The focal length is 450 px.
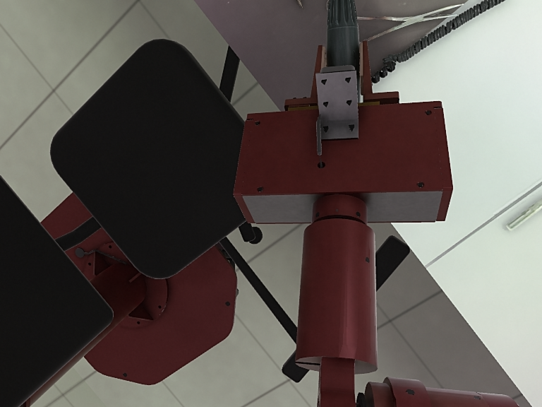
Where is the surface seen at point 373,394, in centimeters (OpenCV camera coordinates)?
(5.2, 9.7, 22.6)

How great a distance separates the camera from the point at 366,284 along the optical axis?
0.853ft

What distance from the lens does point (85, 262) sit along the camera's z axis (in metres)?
1.24

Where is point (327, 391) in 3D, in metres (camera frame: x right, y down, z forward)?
(0.029, 0.096, 0.230)

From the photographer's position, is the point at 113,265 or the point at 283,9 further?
the point at 113,265

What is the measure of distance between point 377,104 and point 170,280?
0.98 metres

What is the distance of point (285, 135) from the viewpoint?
0.32 m

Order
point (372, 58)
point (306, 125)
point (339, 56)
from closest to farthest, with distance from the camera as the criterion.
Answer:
point (306, 125), point (339, 56), point (372, 58)

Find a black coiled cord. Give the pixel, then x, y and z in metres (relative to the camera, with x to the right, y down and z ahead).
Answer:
[418, 48], at (0.154, -0.162, 0.468)

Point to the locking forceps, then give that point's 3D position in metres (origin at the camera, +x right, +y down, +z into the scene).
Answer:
(413, 20), at (0.148, -0.190, 0.463)

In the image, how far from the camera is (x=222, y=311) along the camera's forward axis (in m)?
1.19

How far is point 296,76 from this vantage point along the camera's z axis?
507 mm

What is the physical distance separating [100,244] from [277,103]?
869mm

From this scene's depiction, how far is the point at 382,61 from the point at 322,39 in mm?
70

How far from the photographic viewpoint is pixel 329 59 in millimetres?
378

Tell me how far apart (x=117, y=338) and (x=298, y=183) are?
3.778 ft

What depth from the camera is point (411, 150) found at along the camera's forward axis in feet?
0.96

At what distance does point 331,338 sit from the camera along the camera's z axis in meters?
0.24

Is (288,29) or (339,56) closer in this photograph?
(339,56)
